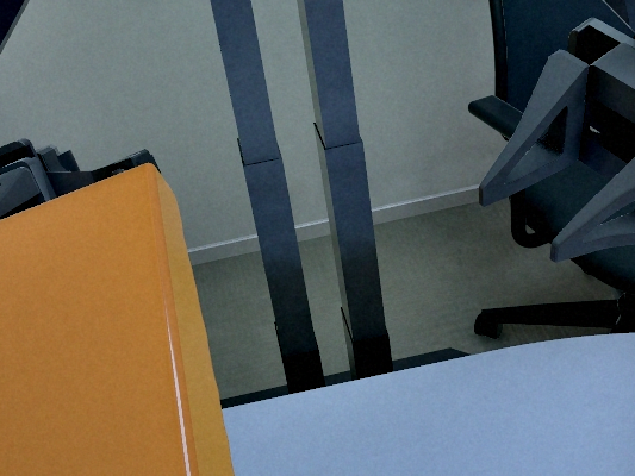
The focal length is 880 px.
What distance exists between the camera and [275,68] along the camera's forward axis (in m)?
2.216

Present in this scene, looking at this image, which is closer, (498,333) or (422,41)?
(498,333)

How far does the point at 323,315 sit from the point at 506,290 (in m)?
0.461

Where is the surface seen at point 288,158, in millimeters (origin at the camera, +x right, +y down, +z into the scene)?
(-77, -213, 2357)

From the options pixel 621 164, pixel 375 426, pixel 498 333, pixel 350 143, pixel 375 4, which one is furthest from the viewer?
pixel 375 4

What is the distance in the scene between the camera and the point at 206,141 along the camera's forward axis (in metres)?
2.285

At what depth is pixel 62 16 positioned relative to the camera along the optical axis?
205.2cm

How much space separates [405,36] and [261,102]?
4.478 ft

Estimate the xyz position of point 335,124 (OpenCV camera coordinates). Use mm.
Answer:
(20, -128, 983)

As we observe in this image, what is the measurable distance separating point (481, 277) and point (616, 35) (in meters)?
1.835

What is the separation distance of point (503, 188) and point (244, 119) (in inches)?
22.68

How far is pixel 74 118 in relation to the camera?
86.09 inches

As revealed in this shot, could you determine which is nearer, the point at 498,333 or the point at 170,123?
the point at 498,333

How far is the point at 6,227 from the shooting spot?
0.535m

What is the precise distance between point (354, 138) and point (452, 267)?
4.380 ft

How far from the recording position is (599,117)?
463 mm

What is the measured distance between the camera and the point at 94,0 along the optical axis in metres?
2.047

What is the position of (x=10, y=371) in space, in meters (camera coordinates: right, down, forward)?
(-0.160, 0.070, 0.459)

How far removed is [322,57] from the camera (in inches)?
36.96

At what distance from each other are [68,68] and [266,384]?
2.936ft

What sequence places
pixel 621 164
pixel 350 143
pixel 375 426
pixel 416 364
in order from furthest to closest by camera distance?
pixel 416 364 > pixel 350 143 > pixel 375 426 > pixel 621 164

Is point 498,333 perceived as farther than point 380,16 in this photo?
No

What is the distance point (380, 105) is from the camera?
232.5 centimetres
